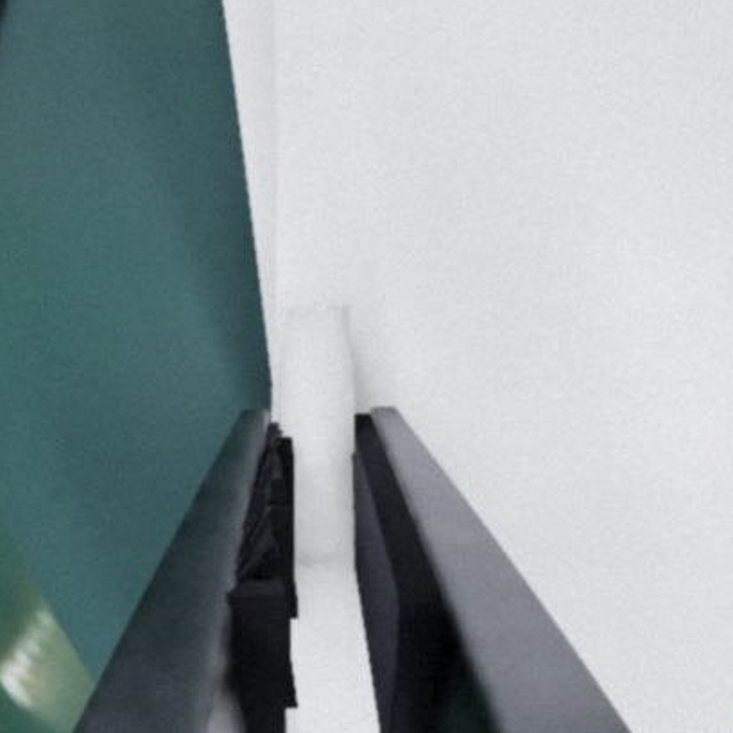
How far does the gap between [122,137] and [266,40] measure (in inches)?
1.37

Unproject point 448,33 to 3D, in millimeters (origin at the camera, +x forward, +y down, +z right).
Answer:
(76, -48, 13)

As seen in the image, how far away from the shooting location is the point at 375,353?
3.25 inches

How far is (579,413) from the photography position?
3.40 inches

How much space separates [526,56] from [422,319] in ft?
0.140

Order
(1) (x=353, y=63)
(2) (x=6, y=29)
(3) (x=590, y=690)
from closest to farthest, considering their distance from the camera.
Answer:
(3) (x=590, y=690)
(1) (x=353, y=63)
(2) (x=6, y=29)

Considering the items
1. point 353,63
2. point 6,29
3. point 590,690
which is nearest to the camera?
point 590,690

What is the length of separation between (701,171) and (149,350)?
0.333 feet

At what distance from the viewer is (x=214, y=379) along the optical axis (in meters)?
0.106

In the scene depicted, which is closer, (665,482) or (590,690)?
(590,690)

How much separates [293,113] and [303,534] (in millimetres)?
58

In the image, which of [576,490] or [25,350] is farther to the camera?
[25,350]

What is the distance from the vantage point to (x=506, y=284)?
8.3 centimetres

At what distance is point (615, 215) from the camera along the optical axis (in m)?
0.081

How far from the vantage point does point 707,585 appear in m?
0.090

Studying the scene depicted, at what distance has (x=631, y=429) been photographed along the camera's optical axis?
0.283 feet

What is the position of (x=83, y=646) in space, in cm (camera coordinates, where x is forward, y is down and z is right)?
(12.8, 7.2, -7.3)

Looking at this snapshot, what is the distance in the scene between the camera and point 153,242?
10.3 centimetres

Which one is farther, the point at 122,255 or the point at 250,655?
the point at 122,255

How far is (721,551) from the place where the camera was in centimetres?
8.9

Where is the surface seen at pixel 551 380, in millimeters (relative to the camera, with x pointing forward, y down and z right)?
(86, 2, 28)

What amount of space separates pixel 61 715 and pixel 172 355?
12.4 cm

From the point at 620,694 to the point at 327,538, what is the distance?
2.90 inches
